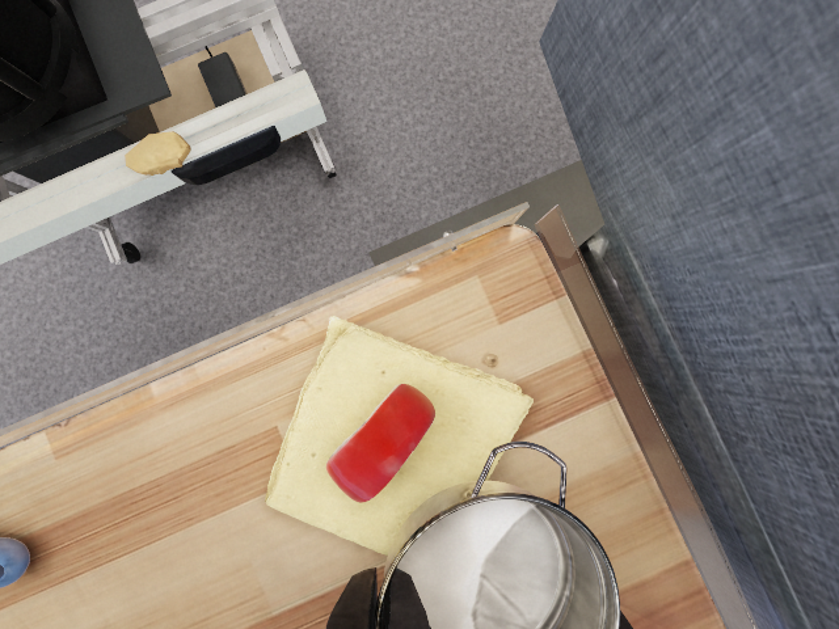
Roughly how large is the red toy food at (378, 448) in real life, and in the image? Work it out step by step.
Real size ≈ 5.9 cm
Edges: (340, 489), (427, 397)
Apparent size = √((427 − 340)² + (489 − 397)²) = 127 px
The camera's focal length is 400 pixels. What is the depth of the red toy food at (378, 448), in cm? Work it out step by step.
Depth = focal length × real size ÷ apparent size = 400 × 5.9 ÷ 127 = 18.6 cm
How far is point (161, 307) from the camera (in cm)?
82.6
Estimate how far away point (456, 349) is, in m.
0.220
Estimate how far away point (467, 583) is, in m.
0.182
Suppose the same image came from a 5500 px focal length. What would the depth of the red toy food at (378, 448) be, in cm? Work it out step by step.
Depth = focal length × real size ÷ apparent size = 5500 × 5.9 ÷ 127 = 255.5 cm
